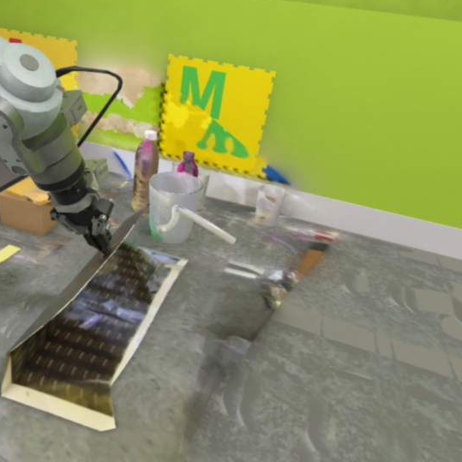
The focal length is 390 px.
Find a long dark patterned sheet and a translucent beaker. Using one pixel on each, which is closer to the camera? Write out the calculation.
Long dark patterned sheet: at (60, 351), depth ~ 62.4 cm
Translucent beaker: at (269, 200), depth ~ 104.7 cm
Compare the depths: 62.4 < 104.7
Closer: long dark patterned sheet
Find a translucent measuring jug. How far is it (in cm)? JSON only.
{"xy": [169, 209], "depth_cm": 88.7}
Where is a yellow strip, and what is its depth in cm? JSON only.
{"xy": [0, 255], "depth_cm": 82.1}
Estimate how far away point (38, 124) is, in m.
0.41
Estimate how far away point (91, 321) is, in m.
0.69
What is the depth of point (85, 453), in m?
0.49
